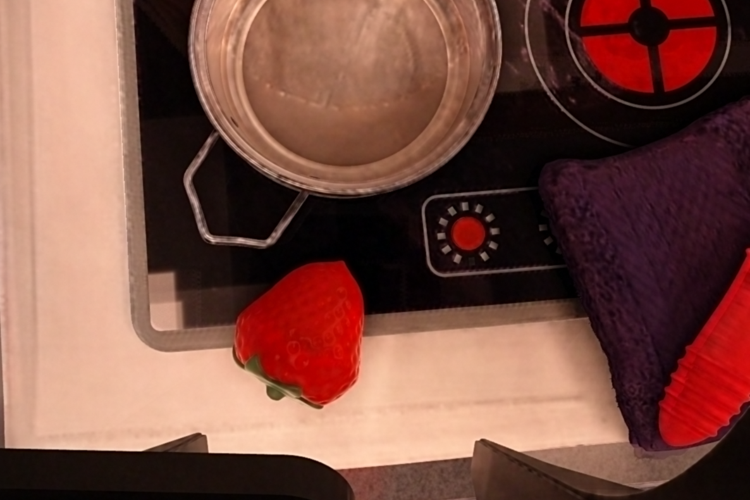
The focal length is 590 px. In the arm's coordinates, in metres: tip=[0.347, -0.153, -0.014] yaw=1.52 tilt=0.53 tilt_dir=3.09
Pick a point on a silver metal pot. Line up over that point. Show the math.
Silver metal pot: pixel (338, 103)
Going straight down, the gripper lands at: (342, 387)
Error right in the image ≈ -0.004 m
Error up in the image ≈ 0.103 m
Image right, in the arm's axes = (cos(yaw), sin(yaw)) = (cos(1.52), sin(1.52)) = (0.051, 0.999)
Image up, in the arm's axes = (-sin(yaw), cos(yaw)) = (-0.999, 0.051)
Move = error right × image right + error up × image up = -0.004 × (0.051, 0.999) + 0.103 × (-0.999, 0.051) = (-0.103, 0.001) m
Target = tip + move = (0.347, -0.153) + (-0.103, 0.001) = (0.244, -0.152) m
Distance to move = √((-0.103)² + 0.001²) = 0.103 m
Lined up to begin with (within 0.02 m)? 0.103 ≥ 0.02, so no
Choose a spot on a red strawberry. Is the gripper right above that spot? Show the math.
Red strawberry: pixel (289, 357)
Going straight down, the gripper lands at: (342, 387)
Error right in the image ≈ -0.015 m
Error up in the image ≈ 0.019 m
Image right, in the arm's axes = (cos(yaw), sin(yaw)) = (cos(1.52), sin(1.52)) = (0.051, 0.999)
Image up, in the arm's axes = (-sin(yaw), cos(yaw)) = (-0.999, 0.051)
Move = error right × image right + error up × image up = -0.015 × (0.051, 0.999) + 0.019 × (-0.999, 0.051) = (-0.020, -0.014) m
Target = tip + move = (0.347, -0.153) + (-0.020, -0.014) = (0.327, -0.167) m
Distance to move = √((-0.020)² + (-0.014)²) = 0.024 m
Lined up (within 0.02 m)? 0.024 ≥ 0.02, so no
